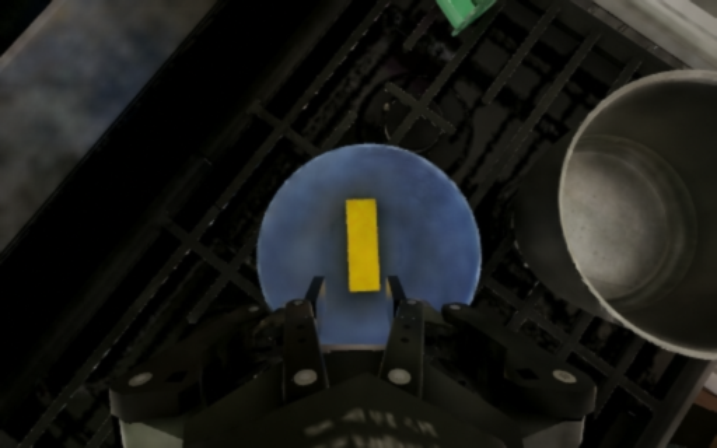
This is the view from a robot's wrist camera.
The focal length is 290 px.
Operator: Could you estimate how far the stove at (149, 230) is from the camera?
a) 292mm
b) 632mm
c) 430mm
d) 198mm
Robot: a)
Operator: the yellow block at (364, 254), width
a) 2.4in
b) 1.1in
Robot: b)
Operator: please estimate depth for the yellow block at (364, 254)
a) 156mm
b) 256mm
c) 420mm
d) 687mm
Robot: b)
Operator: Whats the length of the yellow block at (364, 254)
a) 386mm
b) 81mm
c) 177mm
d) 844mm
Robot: b)
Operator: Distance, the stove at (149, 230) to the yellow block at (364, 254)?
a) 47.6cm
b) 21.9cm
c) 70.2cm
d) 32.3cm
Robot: b)
